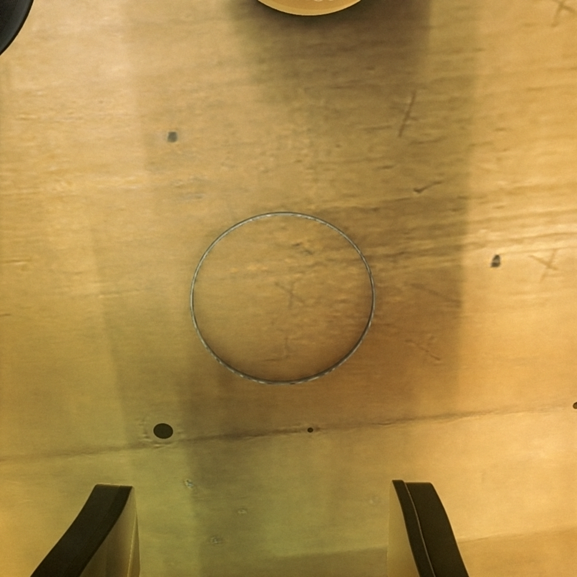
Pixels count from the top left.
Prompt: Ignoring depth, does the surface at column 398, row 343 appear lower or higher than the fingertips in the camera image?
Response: The surface at column 398, row 343 is higher in the camera image.

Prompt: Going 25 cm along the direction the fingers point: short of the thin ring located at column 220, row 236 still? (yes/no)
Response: no

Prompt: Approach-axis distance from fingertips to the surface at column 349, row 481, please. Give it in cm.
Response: 15.9 cm ahead.

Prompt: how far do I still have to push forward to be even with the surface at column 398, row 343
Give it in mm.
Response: 149 mm.

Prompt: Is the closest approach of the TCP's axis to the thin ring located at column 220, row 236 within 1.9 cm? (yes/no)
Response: no

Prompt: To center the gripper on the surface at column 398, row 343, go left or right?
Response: The answer is right.

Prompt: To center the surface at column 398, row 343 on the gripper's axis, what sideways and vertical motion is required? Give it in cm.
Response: Move 5.4 cm right and 1.2 cm down.

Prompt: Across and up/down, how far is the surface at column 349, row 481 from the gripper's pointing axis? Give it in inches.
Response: Move the gripper 1.4 in right and 3.4 in down.

